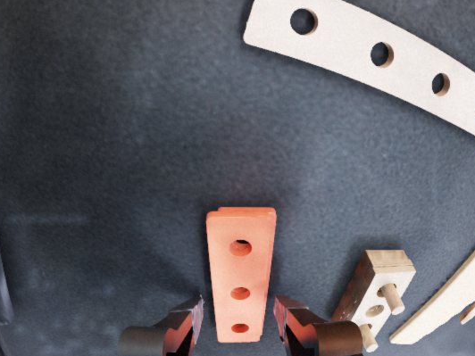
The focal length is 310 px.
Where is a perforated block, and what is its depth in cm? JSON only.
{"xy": [223, 266], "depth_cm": 15.9}
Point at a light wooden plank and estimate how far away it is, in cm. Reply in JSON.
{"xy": [400, 77], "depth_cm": 11.6}
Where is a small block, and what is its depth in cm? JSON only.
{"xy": [374, 256], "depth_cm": 16.5}
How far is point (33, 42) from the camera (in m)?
0.111
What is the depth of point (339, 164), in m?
0.143
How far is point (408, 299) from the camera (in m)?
0.199
